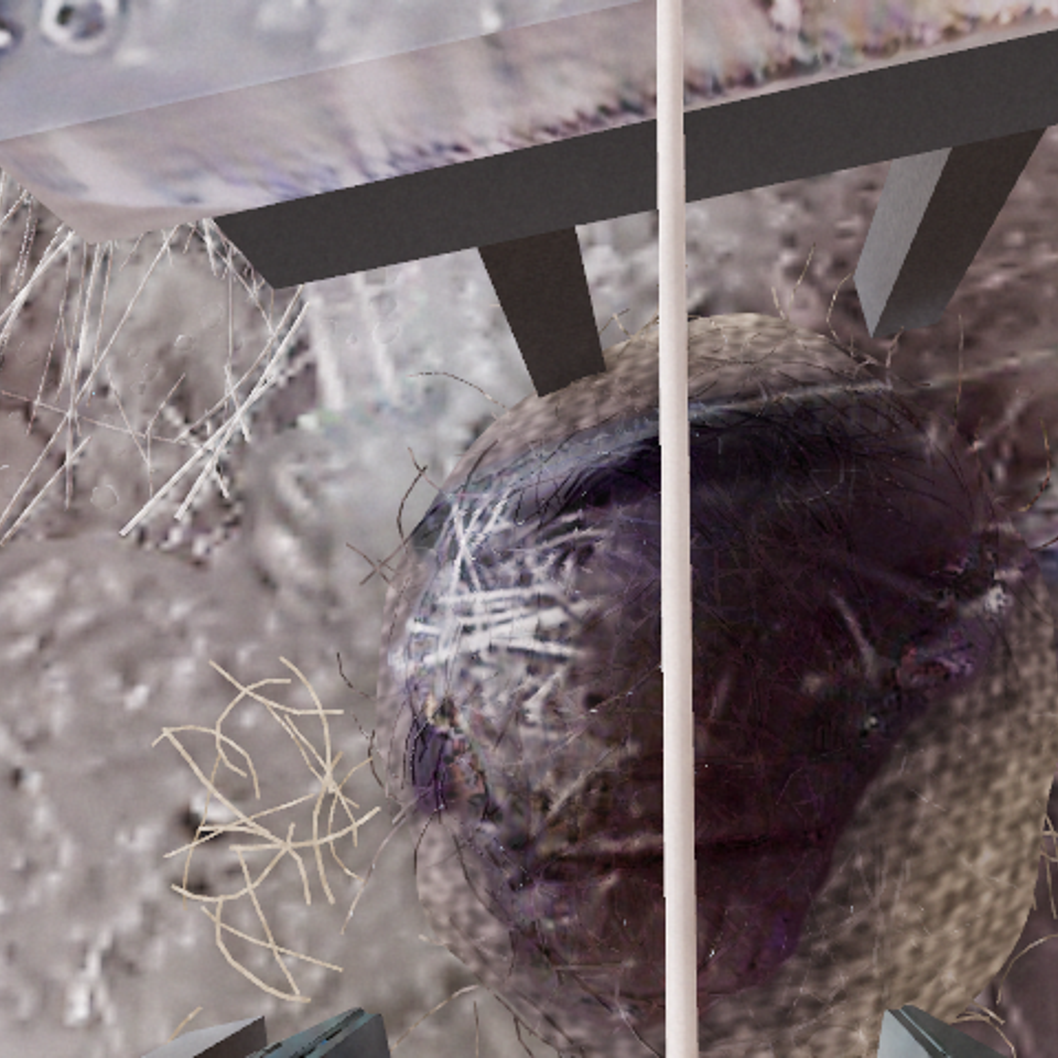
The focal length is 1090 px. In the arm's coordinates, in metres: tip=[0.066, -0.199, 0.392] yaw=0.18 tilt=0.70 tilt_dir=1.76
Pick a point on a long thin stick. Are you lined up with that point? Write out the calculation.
Long thin stick: at (671, 472)
Going straight down, the gripper lands at: (677, 810)
Gap right in the image ≈ 0.003 m
Gap up in the image ≈ 0.056 m
Image right, in the arm's axes = (cos(yaw), sin(yaw)) = (cos(0.18), sin(0.18)) = (0.984, 0.179)
Image up, in the arm's axes = (-sin(yaw), cos(yaw)) = (-0.179, 0.984)
Move = gap right * image right + gap up * image up = 0.003 * (0.984, 0.179) + 0.056 * (-0.179, 0.984) = (-0.007, 0.056) m
New position = tip + move = (0.066, -0.199) + (-0.007, 0.056) = (0.059, -0.143) m
Distance to move = sqrt((-0.007)^2 + 0.056^2) = 0.056 m
Lined up (within 0.02 m)? 0.056 >= 0.02, so no
